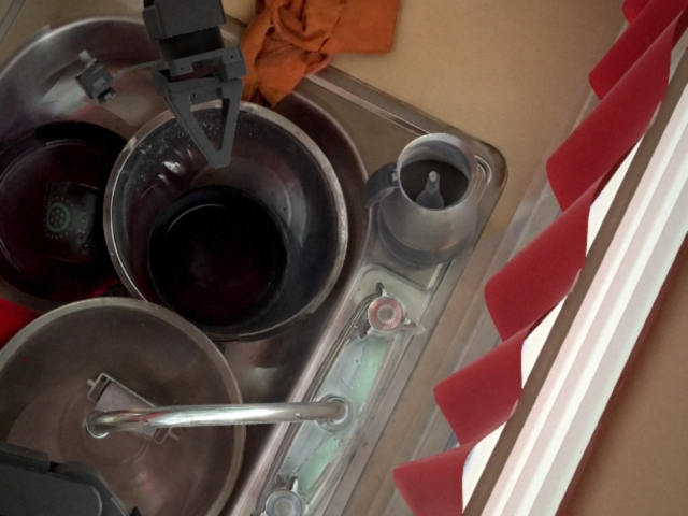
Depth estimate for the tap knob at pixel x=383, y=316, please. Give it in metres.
1.41

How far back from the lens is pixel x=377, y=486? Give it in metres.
1.44

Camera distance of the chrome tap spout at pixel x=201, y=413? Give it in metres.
1.25

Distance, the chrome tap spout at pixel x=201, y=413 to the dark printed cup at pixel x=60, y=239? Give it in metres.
0.38

